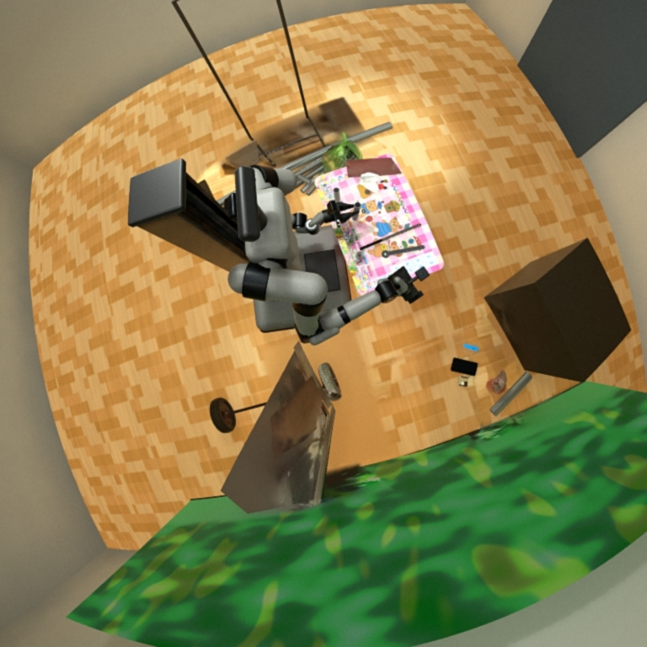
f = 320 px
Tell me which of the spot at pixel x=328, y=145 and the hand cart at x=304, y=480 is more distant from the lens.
The spot at pixel x=328, y=145.

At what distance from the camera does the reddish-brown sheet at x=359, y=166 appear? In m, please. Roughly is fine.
1.4 meters.

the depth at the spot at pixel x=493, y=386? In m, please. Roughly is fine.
1.4 meters.

